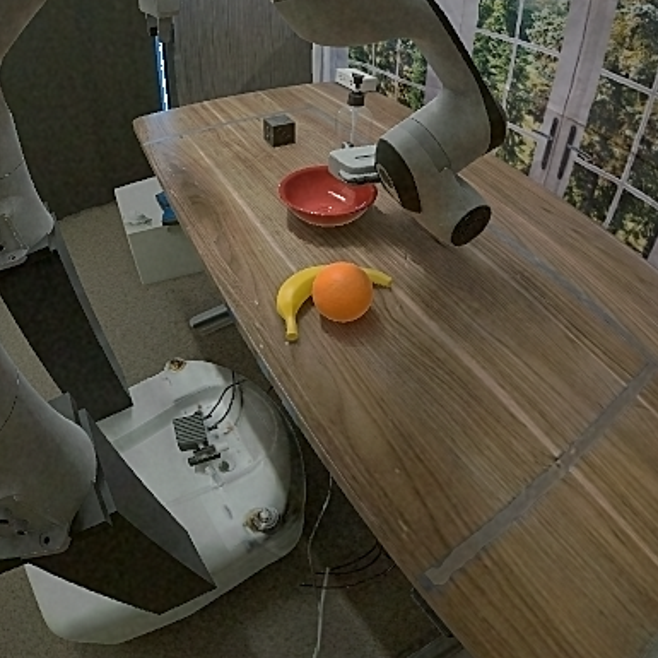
Can you tell how far the surface at <2, 475> is from the camera? Reply in plain English.
=> About 11.4 inches from the camera.
Compare the banana at <294, 291> with the red dish at <313, 183>: which one is closer to the camera? Reply in plain English.
=> Going with the banana.
what is distance between the dispenser bottle at <349, 120> and the red dish at <313, 183>
Reply in plain English.
=> 5.2 inches or so.
